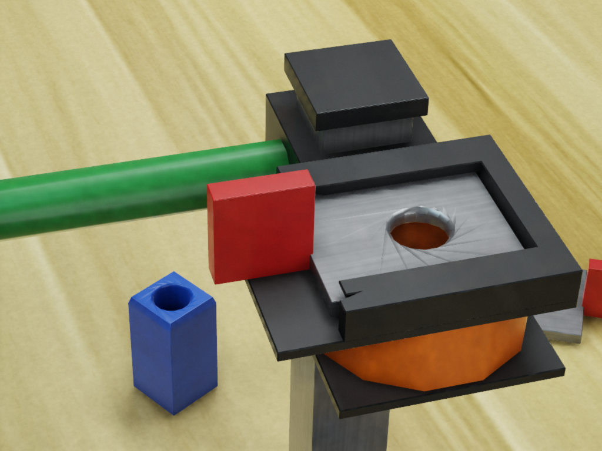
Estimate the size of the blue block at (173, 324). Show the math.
Physical size ≈ 5.5 cm
Edges: (170, 273), (179, 412)
Size in pixels = sqrt((179 - 170)^2 + (412 - 273)^2) = 139 px
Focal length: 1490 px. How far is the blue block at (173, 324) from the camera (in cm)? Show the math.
Depth = focal length * physical size / size in pixels = 1490 * 5.5 / 139 = 59.0 cm
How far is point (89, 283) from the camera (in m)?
0.647
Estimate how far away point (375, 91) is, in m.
0.406
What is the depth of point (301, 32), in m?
0.819
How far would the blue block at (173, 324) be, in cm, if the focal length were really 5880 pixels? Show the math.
Depth = focal length * physical size / size in pixels = 5880 * 5.5 / 139 = 232.7 cm
